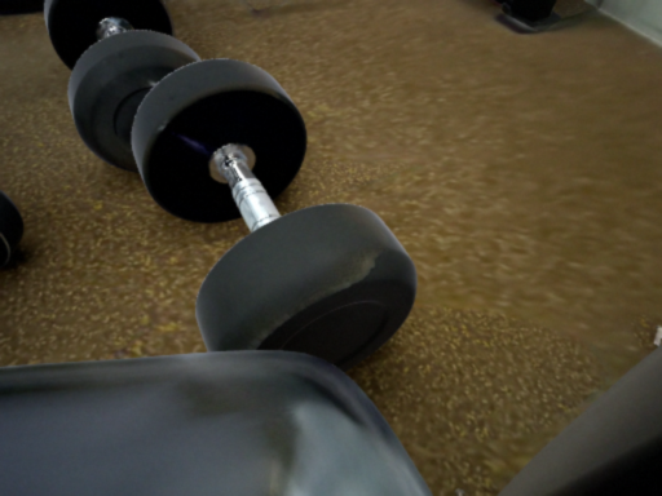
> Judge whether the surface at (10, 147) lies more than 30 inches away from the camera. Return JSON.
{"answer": false}
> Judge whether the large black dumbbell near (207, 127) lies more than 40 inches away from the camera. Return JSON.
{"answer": false}
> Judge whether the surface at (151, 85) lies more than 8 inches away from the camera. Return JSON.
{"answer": true}
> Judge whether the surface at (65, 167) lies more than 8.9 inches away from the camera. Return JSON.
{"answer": true}
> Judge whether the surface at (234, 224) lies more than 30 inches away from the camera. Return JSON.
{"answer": false}
